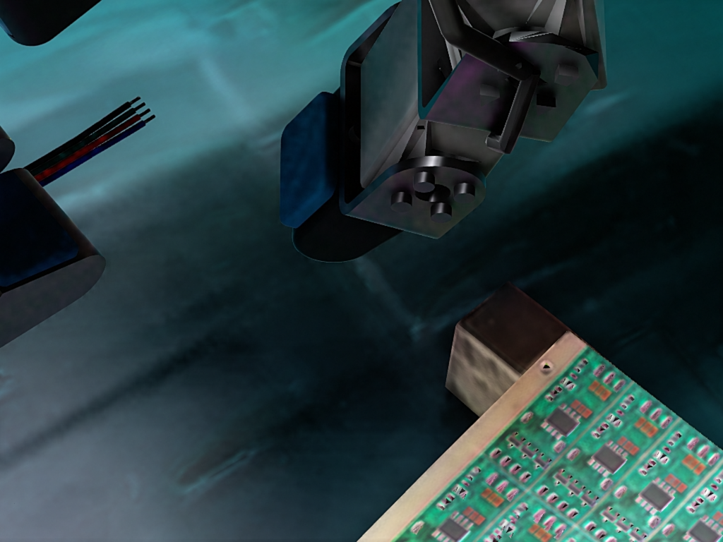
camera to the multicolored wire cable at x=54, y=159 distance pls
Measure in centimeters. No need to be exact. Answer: 54 cm.
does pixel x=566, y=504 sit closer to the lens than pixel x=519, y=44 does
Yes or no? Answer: No.
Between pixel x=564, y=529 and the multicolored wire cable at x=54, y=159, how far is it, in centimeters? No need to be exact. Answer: 12 cm.
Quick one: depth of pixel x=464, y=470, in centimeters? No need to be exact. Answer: 54 cm.
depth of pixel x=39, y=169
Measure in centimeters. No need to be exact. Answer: 54 cm.
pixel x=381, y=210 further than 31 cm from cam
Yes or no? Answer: Yes.
